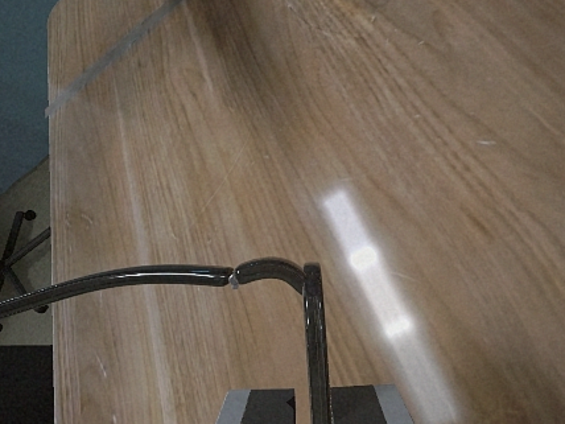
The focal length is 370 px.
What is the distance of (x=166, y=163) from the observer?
325mm

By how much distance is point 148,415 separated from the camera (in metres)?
0.26

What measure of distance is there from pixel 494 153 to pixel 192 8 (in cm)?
32.7

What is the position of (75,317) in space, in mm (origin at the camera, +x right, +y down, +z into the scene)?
(-173, 88, 325)

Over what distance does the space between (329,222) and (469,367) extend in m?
0.10

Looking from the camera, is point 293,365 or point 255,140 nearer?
point 293,365

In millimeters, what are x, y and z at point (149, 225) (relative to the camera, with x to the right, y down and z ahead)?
(-108, 11, 312)

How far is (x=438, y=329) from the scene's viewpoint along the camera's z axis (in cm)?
18.2

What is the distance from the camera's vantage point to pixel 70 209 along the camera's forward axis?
37.8 centimetres

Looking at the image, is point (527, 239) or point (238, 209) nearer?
point (527, 239)

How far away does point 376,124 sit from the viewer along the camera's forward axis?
0.762 ft

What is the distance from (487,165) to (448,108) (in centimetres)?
4.2

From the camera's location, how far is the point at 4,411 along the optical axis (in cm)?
48.1

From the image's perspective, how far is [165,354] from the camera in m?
0.26

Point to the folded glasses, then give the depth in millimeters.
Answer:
(313, 318), 69 millimeters

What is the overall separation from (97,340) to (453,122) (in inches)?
11.87

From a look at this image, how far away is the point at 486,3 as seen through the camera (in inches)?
8.58

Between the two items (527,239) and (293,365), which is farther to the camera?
(293,365)
